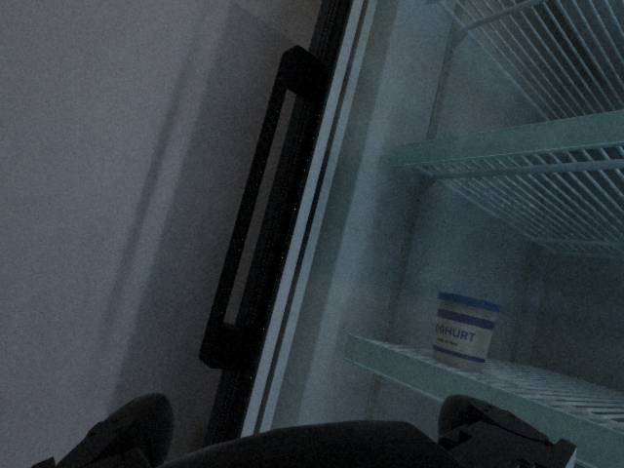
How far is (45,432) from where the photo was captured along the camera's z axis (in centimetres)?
54.2

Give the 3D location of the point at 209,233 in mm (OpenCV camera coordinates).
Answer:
(-170, -1, 665)

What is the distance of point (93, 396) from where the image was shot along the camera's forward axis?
57.4cm

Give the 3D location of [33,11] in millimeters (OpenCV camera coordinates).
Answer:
(-354, -284, 513)

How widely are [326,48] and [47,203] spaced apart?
411 mm

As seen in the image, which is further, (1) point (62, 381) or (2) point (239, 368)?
(1) point (62, 381)

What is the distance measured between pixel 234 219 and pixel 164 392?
0.297 metres

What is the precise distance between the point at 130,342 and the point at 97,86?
14.58 inches

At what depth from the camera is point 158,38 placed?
0.604m

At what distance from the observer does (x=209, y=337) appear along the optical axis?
17.12 inches

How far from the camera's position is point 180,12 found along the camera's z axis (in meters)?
0.622

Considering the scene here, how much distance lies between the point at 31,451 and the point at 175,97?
1.751 ft

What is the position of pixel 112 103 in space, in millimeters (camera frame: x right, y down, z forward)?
(-283, -185, 571)

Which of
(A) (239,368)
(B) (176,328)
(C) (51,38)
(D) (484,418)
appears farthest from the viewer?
(B) (176,328)

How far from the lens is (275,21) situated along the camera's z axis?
0.721m

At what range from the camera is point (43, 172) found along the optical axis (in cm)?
52.7

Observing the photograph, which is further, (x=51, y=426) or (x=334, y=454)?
(x=51, y=426)

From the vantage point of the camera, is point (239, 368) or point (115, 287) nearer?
point (239, 368)

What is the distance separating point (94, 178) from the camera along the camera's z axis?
562mm

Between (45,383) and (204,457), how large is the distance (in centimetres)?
60.5

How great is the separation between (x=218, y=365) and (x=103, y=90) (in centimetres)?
41.4

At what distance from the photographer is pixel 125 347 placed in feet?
1.957

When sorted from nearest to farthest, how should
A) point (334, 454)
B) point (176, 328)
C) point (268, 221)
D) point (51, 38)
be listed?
point (334, 454) < point (268, 221) < point (51, 38) < point (176, 328)
